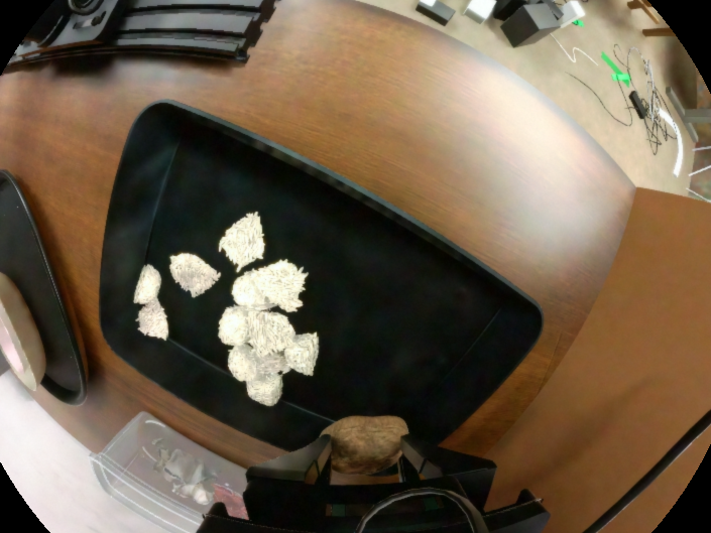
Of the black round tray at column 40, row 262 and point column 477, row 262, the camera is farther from the black round tray at column 40, row 262.
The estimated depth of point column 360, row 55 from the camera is 13.2 cm.
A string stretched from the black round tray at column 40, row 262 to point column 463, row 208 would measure 43.1 cm.
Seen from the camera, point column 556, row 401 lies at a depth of 18.8 cm.
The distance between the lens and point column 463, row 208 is 16.1 cm.
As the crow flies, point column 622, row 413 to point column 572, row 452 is 5.7 cm.
